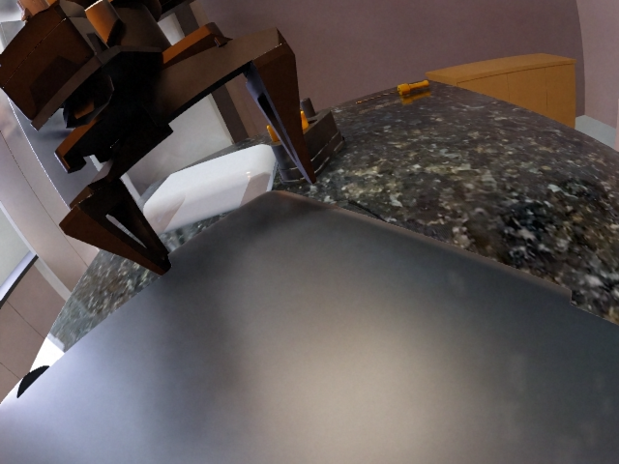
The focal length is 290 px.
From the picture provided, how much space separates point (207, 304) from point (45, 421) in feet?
0.34

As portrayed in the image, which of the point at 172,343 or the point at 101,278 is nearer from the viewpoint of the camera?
the point at 172,343

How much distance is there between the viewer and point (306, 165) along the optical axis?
0.511ft

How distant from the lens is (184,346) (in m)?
0.09

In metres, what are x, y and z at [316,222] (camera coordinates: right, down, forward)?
(0.003, -0.004, 0.130)

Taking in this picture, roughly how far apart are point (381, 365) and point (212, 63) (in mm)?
132

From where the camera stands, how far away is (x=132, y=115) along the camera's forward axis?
0.448 ft

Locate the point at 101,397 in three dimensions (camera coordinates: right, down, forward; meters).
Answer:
(-0.079, 0.063, 0.076)

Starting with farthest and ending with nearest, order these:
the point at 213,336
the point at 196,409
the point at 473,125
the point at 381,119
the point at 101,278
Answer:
the point at 381,119 → the point at 101,278 → the point at 473,125 → the point at 213,336 → the point at 196,409

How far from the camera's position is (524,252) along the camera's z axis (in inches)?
4.76

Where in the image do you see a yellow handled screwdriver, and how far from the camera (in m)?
(400, 90), 0.416 m

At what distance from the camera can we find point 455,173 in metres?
0.20

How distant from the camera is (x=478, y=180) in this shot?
18.1 cm

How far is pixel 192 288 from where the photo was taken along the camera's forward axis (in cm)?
11.6

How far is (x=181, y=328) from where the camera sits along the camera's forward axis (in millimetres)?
97

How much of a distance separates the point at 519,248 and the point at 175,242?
28.7 cm

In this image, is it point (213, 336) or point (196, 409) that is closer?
point (196, 409)

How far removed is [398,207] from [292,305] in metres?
0.13
